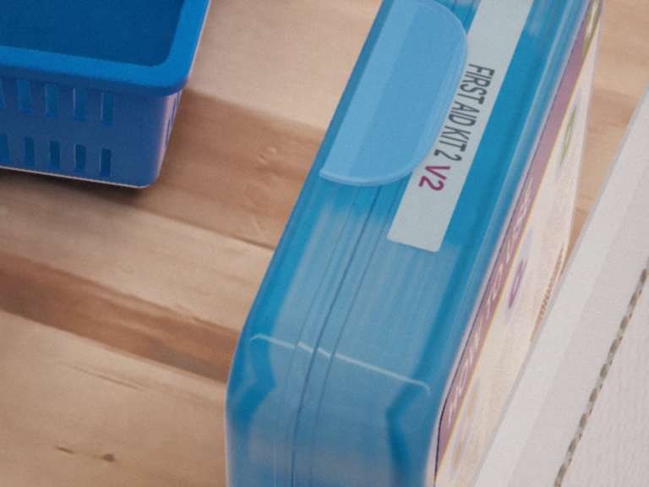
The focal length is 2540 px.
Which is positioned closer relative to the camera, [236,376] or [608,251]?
[608,251]

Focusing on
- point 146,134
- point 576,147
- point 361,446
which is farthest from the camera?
point 146,134

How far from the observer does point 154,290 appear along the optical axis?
67.1cm

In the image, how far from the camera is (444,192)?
516 mm

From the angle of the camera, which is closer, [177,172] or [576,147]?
[576,147]

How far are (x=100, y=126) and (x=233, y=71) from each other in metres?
0.07

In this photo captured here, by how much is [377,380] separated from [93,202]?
214mm

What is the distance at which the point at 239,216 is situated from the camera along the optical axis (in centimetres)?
68.7

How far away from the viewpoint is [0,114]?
66.5 cm

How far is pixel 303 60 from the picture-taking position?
722 millimetres

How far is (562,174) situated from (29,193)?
0.16 meters

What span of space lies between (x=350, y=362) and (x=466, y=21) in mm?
92

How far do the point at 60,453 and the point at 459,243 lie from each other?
6.63 inches

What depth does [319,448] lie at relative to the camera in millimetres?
496

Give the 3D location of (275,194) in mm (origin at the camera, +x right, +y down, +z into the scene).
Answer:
(-13, -13, 692)

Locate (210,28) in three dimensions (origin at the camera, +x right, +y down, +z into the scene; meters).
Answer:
(-0.033, -0.062, 0.728)

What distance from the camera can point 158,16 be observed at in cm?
72.6

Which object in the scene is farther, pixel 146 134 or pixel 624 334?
pixel 146 134

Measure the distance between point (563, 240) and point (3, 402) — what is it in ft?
0.49

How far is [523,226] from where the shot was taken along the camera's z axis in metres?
0.55

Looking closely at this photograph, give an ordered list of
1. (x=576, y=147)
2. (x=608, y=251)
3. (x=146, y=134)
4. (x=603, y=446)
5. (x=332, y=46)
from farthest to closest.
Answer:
1. (x=332, y=46)
2. (x=146, y=134)
3. (x=576, y=147)
4. (x=603, y=446)
5. (x=608, y=251)

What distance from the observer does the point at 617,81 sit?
0.72 m

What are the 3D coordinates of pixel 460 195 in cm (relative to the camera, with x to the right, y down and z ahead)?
(2.8, -1.0, 51.7)
